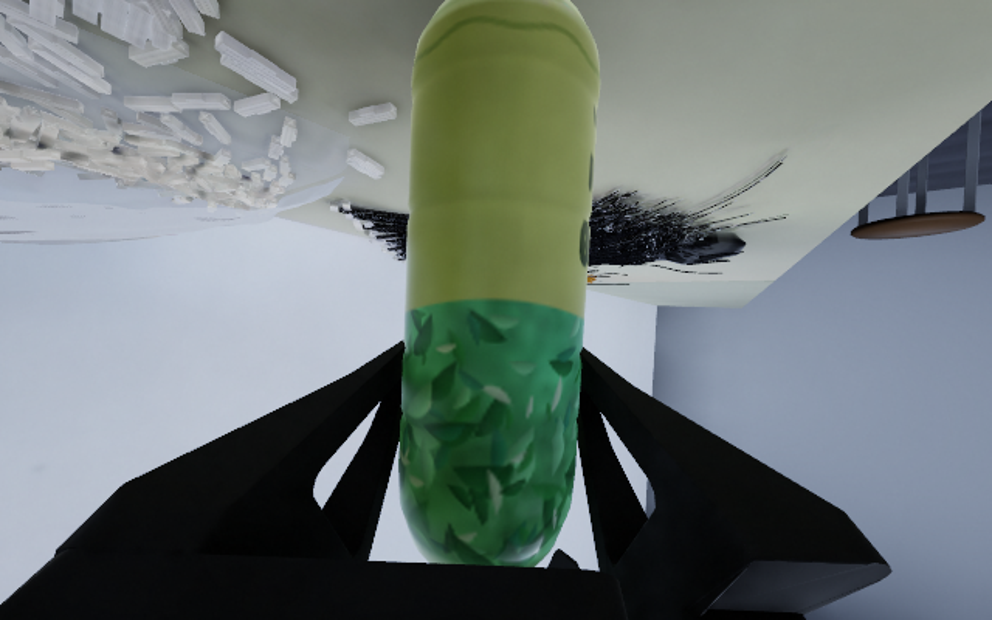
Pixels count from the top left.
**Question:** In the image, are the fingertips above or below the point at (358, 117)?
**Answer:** below

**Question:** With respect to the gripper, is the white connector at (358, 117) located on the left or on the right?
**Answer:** left

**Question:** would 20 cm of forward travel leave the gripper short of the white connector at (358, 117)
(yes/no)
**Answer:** no

